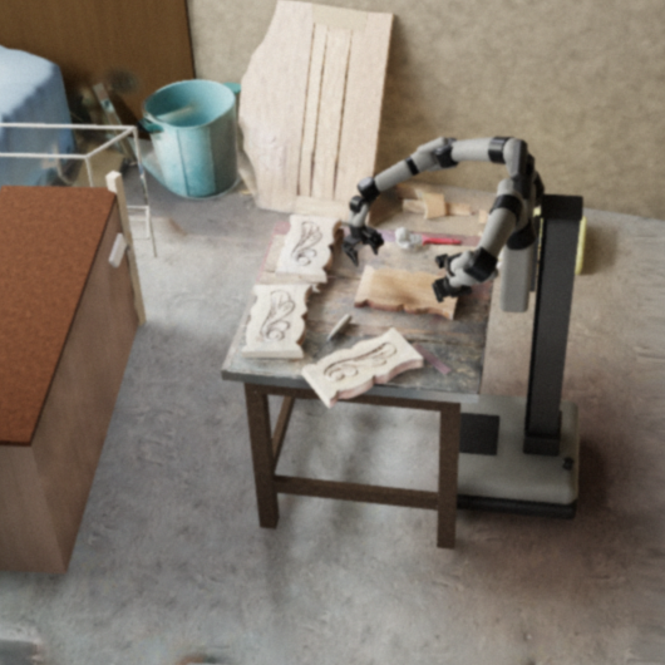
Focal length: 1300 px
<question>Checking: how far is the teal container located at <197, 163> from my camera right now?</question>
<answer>~6.03 metres.</answer>
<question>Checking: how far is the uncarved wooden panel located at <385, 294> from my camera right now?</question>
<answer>~4.30 metres.</answer>
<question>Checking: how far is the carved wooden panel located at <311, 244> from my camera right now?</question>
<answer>~4.46 metres.</answer>
